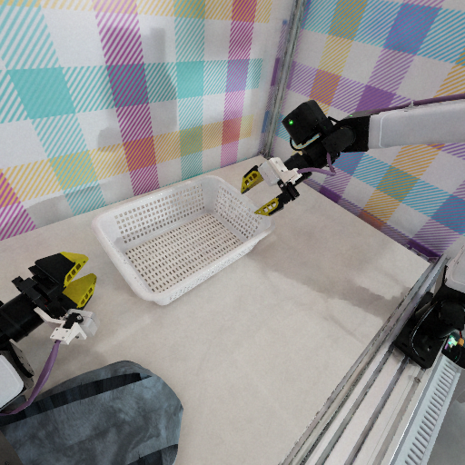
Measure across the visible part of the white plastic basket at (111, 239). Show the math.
Physical span ≈ 25.1 cm
Edge pixels: (161, 190), (214, 274)
Span in pixels = √((214 − 161)² + (274 − 190)²) = 99 px
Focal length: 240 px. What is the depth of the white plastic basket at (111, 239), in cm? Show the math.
Depth = focal length × physical span ÷ span in pixels = 240 × 25.1 ÷ 99 = 60.8 cm
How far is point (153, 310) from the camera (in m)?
0.507
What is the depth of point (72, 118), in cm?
54.7
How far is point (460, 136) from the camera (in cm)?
34.3
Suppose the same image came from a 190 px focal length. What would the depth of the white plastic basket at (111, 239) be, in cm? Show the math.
Depth = focal length × physical span ÷ span in pixels = 190 × 25.1 ÷ 99 = 48.2 cm
